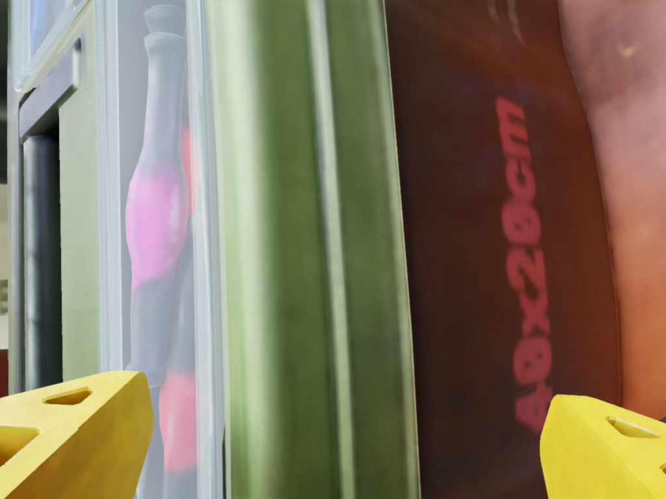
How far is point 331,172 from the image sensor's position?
0.369 feet

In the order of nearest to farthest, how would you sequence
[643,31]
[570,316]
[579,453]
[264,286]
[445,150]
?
[579,453], [264,286], [445,150], [570,316], [643,31]

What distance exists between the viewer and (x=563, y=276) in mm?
205

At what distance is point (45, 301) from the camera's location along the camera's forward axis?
0.708ft

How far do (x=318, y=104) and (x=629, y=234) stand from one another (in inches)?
7.08

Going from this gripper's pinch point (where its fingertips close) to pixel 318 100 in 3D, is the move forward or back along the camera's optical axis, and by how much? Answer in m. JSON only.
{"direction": "forward", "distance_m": 0.019}

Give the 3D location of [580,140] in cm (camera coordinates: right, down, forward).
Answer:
(10.2, -4.5, 23.7)

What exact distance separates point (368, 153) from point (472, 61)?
0.276 feet

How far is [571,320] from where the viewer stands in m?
0.21

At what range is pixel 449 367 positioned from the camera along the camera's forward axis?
0.15m

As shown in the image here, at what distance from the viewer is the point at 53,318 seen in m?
0.21

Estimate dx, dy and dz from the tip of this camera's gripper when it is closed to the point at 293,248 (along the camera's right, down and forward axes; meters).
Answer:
(-0.009, -0.026, 0.012)

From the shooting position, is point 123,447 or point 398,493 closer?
point 123,447

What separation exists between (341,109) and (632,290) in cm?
18.1

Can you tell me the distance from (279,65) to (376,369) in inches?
2.45

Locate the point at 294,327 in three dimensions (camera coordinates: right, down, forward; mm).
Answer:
(-7, 14, 106)

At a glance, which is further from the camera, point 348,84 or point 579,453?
point 348,84

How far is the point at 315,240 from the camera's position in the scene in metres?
0.11

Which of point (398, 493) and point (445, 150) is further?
point (445, 150)

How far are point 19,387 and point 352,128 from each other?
188 millimetres

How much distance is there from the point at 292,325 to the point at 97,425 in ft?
0.12

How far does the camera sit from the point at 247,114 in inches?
4.28

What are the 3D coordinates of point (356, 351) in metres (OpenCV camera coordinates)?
(0.004, 0.019, 0.109)

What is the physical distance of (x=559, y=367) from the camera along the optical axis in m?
0.20

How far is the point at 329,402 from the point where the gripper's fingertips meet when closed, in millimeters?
13

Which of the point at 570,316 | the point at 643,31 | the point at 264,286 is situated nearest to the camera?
the point at 264,286

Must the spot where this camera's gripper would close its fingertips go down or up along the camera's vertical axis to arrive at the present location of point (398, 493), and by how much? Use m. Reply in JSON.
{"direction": "down", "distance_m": 0.022}
